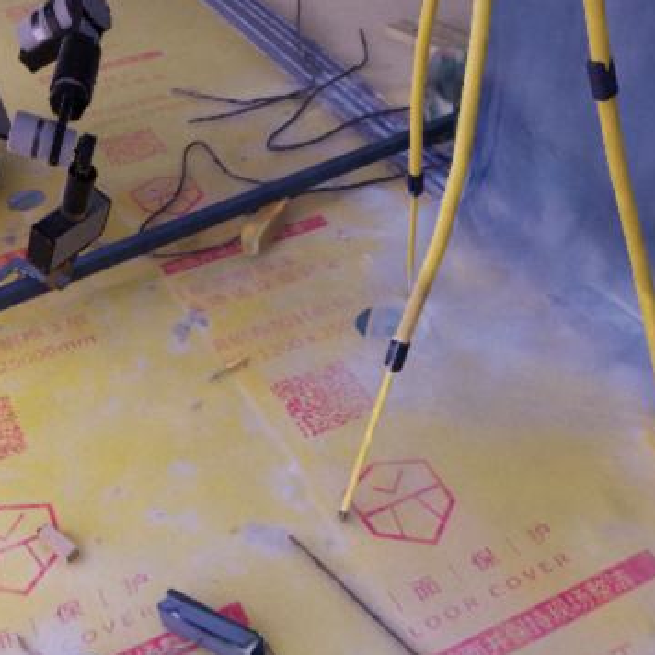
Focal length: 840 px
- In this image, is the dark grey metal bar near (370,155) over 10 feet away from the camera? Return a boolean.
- False
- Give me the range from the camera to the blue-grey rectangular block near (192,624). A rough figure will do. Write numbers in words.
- Three feet
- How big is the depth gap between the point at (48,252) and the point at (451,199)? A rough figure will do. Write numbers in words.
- One foot
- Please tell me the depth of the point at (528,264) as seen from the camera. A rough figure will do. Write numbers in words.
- Five feet
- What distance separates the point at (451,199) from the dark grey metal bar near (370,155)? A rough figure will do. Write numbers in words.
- Three feet
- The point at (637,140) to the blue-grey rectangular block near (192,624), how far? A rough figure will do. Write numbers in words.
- Three feet
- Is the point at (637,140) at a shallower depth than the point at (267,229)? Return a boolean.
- True
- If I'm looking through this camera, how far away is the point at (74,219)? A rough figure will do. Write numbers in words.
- Four feet
